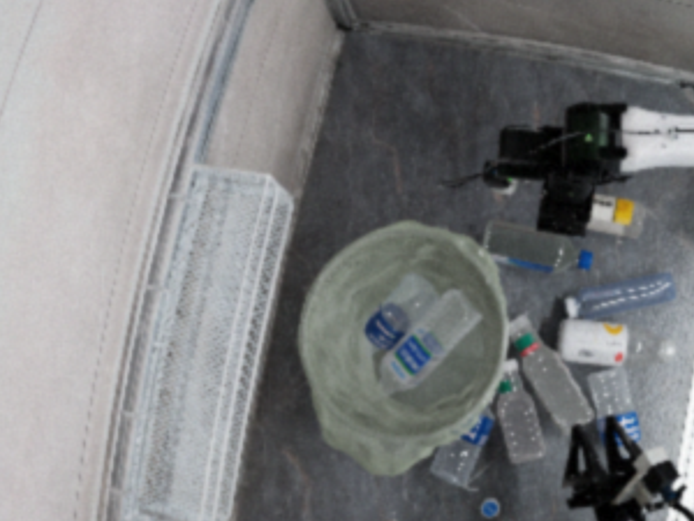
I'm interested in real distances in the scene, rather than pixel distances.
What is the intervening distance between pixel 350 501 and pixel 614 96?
0.84 metres

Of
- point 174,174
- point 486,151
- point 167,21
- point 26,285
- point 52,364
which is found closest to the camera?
point 26,285

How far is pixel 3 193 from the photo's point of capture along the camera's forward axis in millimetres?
552

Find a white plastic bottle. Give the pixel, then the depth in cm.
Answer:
(611,339), 102.7 cm

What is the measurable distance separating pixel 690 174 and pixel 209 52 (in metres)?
0.81

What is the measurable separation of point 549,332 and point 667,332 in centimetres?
20.0

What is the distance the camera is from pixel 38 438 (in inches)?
25.46

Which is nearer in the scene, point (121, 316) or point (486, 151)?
point (121, 316)

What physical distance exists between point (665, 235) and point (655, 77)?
0.31 m

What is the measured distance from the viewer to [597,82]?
46.20 inches

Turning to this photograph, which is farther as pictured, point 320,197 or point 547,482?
point 320,197

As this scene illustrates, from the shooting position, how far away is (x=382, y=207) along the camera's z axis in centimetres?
121.2

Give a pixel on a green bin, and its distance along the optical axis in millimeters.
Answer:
(338, 371), 965 millimeters

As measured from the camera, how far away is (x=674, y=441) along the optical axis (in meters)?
1.04

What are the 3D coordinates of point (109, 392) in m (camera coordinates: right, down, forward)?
(-0.279, 0.149, 0.785)

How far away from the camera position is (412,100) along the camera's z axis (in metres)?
1.24

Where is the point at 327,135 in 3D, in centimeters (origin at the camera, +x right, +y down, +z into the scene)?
(-3.8, -22.2, 125.8)

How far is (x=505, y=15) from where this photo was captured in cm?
119.9

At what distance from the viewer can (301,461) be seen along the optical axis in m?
1.16
